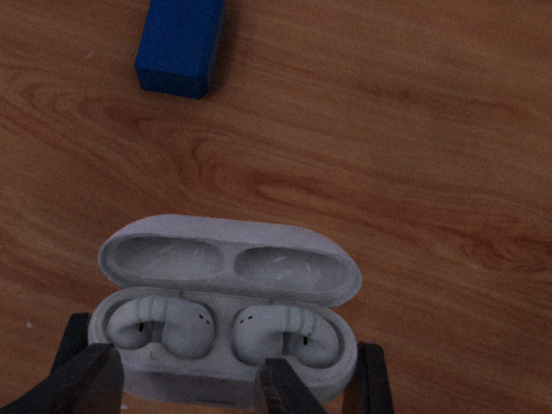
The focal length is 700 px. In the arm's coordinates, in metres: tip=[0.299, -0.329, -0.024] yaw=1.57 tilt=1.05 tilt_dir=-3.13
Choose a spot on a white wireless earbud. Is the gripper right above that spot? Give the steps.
White wireless earbud: pixel (123, 326)
Going straight down, the gripper lands at: (195, 351)
Error right in the image ≈ -0.017 m
Error up in the image ≈ 0.005 m
Image right, in the arm's axes = (cos(yaw), sin(yaw)) = (cos(1.57), sin(1.57)) = (0.001, 1.000)
Image up, in the arm's axes = (-sin(yaw), cos(yaw)) = (-1.000, 0.001)
Move = error right × image right + error up × image up = -0.017 × (0.001, 1.000) + 0.005 × (-1.000, 0.001) = (-0.005, -0.017) m
New position = tip + move = (0.299, -0.329) + (-0.005, -0.017) = (0.294, -0.346) m
Distance to move = √((-0.005)² + (-0.017)²) = 0.018 m
Lined up (within 0.02 m)? 0.018 < 0.02, so yes
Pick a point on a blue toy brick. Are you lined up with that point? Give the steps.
Blue toy brick: pixel (180, 24)
Going straight down, the gripper lands at: (195, 351)
Error right in the image ≈ -0.029 m
Error up in the image ≈ 0.208 m
Image right, in the arm's axes = (cos(yaw), sin(yaw)) = (cos(1.57), sin(1.57)) = (0.001, 1.000)
Image up, in the arm's axes = (-sin(yaw), cos(yaw)) = (-1.000, 0.001)
Move = error right × image right + error up × image up = -0.029 × (0.001, 1.000) + 0.208 × (-1.000, 0.001) = (-0.208, -0.029) m
New position = tip + move = (0.299, -0.329) + (-0.208, -0.029) = (0.091, -0.358) m
Distance to move = √((-0.208)² + (-0.029)²) = 0.210 m
Lined up (within 0.02 m)? 0.210 ≥ 0.02, so no
